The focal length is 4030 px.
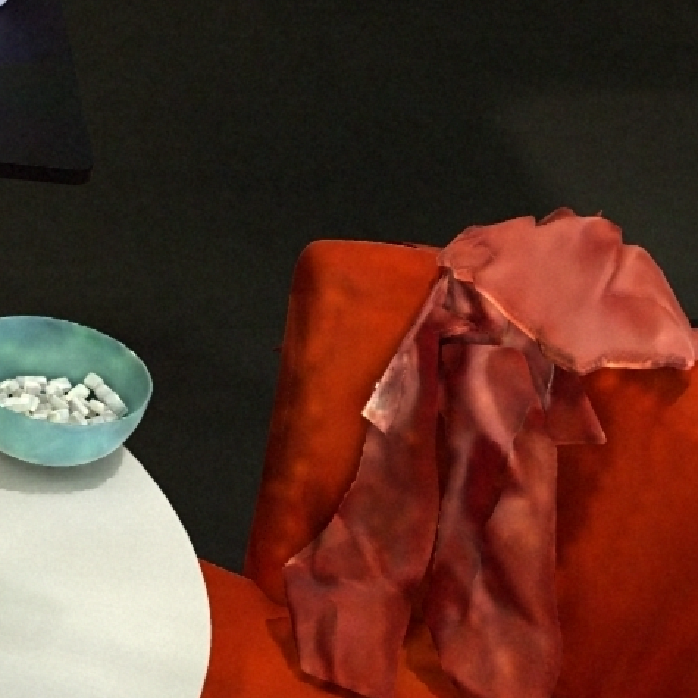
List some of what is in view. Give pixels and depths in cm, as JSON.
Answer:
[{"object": "teal bowl", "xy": [74, 353], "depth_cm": 356.5}, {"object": "pink cloth", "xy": [520, 385], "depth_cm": 378.5}]

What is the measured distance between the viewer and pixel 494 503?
12.526 feet

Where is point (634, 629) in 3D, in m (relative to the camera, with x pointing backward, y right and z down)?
(-3.824, 0.271, 0.267)

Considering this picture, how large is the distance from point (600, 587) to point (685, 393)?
0.21 meters

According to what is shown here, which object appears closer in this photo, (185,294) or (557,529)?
(557,529)

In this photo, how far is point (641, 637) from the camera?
381.5cm

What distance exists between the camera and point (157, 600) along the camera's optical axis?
3.35m

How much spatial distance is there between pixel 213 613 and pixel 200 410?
1.11m

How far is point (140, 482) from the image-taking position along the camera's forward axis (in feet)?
11.46

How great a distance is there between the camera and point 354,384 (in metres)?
3.86

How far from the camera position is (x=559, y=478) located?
3.87 meters

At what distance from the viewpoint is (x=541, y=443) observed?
3773 mm

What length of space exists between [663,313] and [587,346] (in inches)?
3.32

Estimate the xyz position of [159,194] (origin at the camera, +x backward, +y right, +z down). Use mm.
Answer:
(-5431, -255, -208)

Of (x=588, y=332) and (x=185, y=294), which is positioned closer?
(x=588, y=332)

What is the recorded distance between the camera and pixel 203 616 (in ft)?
10.98

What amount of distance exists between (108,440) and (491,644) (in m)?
0.55

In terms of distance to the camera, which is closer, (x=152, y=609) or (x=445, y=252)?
(x=152, y=609)
